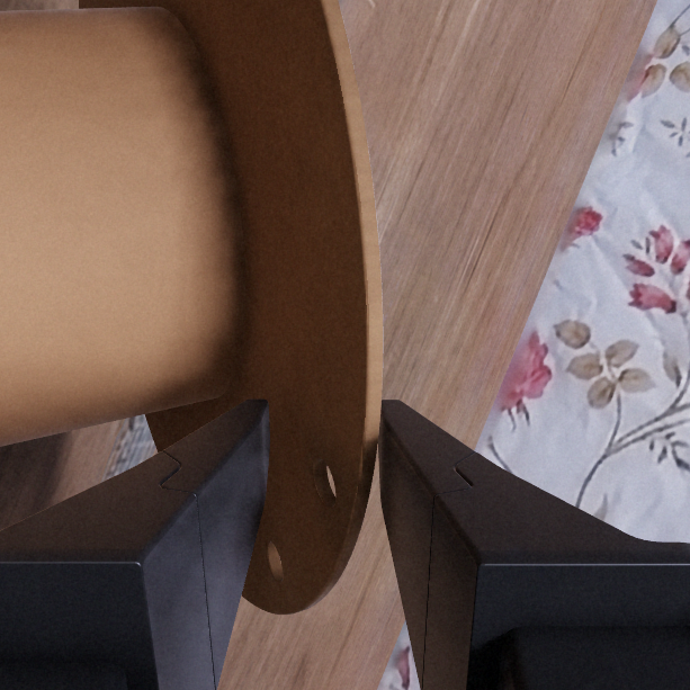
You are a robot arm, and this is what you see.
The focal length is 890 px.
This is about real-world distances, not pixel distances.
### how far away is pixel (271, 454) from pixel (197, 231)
5 cm.

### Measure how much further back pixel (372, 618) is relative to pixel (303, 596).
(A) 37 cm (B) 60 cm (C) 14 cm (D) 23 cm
A

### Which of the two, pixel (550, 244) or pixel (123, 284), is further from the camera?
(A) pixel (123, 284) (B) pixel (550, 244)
B

